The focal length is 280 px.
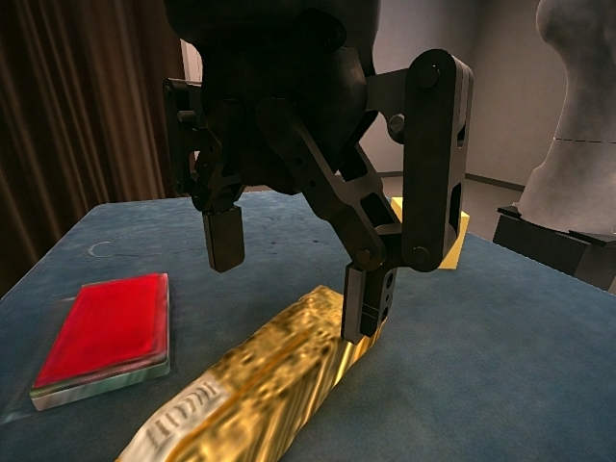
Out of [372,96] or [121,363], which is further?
[121,363]

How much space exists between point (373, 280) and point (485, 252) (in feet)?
1.164

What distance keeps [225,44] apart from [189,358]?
20.1cm

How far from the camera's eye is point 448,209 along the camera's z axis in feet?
0.254

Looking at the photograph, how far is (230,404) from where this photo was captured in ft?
0.425

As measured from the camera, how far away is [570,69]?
16.98 inches

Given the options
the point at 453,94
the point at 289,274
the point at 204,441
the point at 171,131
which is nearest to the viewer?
the point at 453,94

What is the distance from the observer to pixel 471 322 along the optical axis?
250mm

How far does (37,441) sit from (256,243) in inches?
10.49

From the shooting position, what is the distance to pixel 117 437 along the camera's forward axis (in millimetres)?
155

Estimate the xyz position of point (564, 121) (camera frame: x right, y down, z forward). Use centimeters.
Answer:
(41.4, -17.6, 44.9)

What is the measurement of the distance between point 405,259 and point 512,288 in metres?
0.293

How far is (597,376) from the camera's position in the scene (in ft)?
0.657

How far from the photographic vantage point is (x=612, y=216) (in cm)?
42.5

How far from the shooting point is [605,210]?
1.400 ft

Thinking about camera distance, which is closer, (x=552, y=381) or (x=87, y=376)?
(x=87, y=376)

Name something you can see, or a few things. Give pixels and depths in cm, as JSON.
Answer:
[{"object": "red box", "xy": [109, 320], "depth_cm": 22.0}]

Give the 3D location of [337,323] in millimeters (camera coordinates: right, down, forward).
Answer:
(19, 61, 181)
